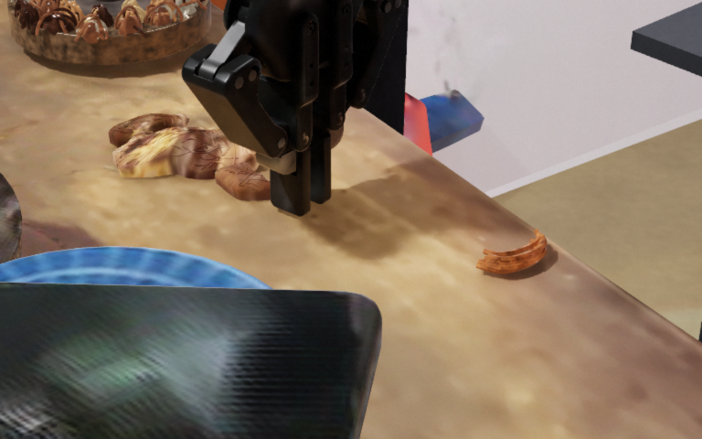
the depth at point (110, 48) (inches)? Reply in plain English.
I'd estimate 33.1 in.

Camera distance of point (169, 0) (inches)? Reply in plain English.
I'd say 34.0 in.

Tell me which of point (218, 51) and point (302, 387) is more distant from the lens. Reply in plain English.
Point (218, 51) is deeper.

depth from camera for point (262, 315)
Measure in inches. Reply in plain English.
It's roughly 16.9 in from the lens.

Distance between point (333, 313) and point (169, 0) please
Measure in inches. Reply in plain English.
About 18.5 in, straight-line.

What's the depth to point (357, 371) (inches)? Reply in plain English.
About 16.0 in from the camera.

